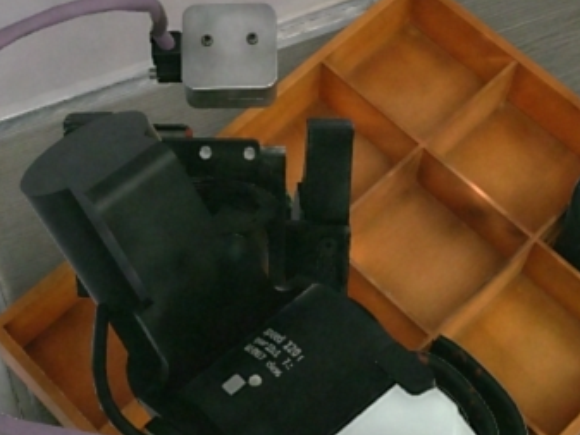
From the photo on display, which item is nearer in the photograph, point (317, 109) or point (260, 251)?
point (260, 251)

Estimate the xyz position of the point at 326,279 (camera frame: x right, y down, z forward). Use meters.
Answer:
(0.018, 0.031, 0.625)

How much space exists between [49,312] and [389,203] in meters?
0.216

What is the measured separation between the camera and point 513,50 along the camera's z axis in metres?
0.772

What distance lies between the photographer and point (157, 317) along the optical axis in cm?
46.1

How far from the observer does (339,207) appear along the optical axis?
61.3 cm

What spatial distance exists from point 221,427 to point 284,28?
1.552ft

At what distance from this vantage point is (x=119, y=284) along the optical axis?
47.6 centimetres

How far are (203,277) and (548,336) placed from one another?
32.8cm

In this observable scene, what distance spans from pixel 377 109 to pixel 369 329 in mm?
329

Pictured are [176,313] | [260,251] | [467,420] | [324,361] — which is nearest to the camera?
[324,361]

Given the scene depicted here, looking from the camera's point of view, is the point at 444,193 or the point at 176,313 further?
the point at 444,193

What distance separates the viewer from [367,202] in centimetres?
73.3

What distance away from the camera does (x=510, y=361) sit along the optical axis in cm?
73.1

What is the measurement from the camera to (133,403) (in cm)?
66.8

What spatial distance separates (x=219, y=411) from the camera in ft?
1.410

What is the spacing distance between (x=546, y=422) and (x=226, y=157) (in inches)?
10.31

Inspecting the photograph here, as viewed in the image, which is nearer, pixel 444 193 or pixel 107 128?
pixel 107 128

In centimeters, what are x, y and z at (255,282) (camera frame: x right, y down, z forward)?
(-1.3, 2.5, 48.0)

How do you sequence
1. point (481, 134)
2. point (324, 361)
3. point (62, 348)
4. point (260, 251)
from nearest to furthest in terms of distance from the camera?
1. point (324, 361)
2. point (260, 251)
3. point (62, 348)
4. point (481, 134)

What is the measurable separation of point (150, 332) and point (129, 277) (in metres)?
0.023

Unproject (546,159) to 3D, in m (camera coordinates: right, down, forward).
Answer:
(0.158, -0.036, 0.790)

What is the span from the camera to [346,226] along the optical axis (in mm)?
610
